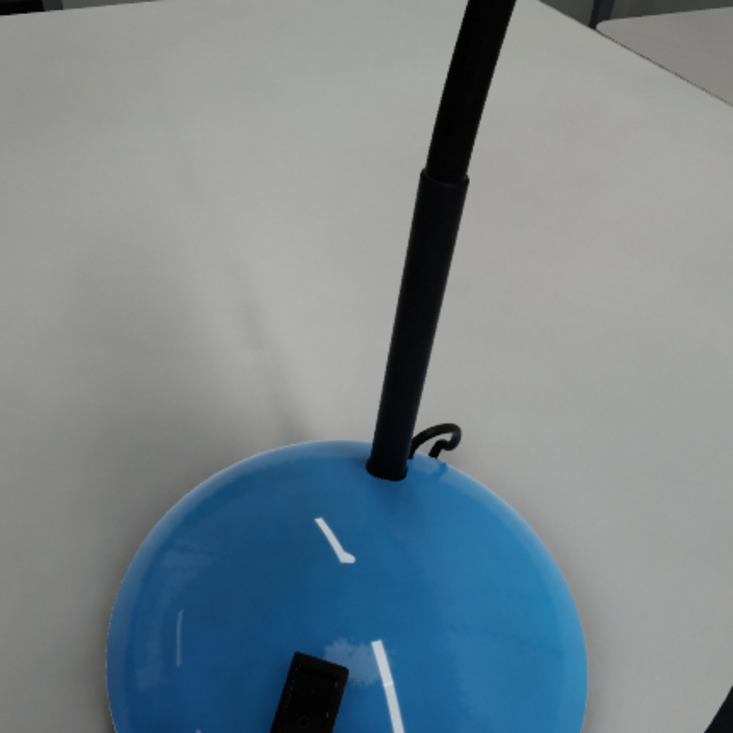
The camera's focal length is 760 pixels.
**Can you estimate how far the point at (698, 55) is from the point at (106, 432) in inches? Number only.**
23.1

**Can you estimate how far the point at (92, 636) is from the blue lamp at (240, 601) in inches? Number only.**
2.5

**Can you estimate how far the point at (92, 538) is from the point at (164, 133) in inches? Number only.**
12.9

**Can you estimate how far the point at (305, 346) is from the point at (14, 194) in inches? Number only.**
8.8

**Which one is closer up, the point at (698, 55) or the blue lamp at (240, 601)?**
blue lamp at (240, 601)

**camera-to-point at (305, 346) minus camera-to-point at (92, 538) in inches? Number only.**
3.2

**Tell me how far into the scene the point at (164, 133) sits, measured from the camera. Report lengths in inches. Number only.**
20.0

